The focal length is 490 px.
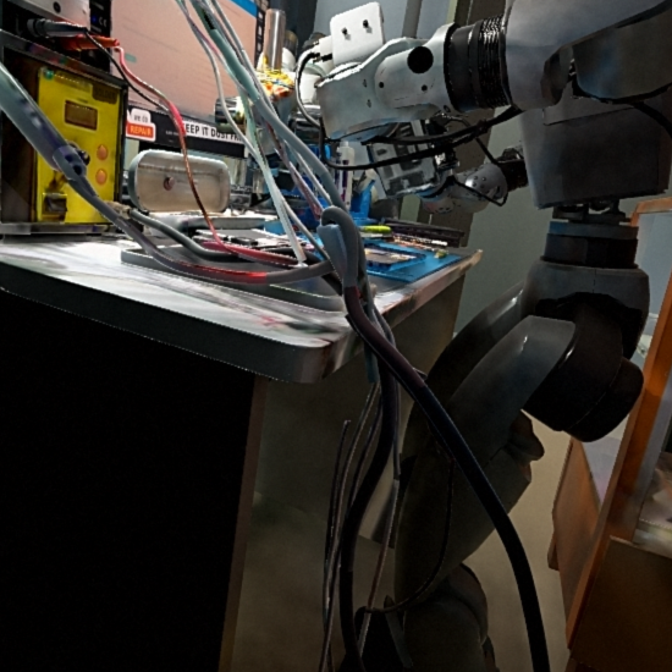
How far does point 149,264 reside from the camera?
0.312m

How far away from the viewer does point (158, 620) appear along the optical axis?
0.294 meters

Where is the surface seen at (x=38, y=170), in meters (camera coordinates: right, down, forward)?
(-0.220, -0.123, 0.338)

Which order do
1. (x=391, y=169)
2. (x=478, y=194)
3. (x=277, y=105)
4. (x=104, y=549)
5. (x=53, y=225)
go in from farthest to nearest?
(x=478, y=194) > (x=391, y=169) > (x=277, y=105) > (x=53, y=225) > (x=104, y=549)

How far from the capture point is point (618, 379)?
443 millimetres

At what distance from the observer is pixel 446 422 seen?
0.212 metres

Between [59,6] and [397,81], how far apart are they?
251 mm

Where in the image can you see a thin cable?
(373, 395)

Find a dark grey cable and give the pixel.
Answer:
(347, 563)

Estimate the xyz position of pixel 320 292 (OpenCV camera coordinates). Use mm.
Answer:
(-10, -26, 287)

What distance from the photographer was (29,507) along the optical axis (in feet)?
1.061

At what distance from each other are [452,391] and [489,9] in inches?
80.63

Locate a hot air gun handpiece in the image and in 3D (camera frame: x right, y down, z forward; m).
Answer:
(53, 150), at (-0.173, -0.113, 0.279)

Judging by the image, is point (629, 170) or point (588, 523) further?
point (588, 523)

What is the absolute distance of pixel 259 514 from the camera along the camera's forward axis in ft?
4.025

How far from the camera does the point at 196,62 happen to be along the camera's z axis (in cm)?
61.0

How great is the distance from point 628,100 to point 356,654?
0.356m

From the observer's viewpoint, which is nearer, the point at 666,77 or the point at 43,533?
the point at 666,77

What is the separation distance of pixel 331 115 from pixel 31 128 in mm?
212

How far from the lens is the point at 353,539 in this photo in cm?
25.9
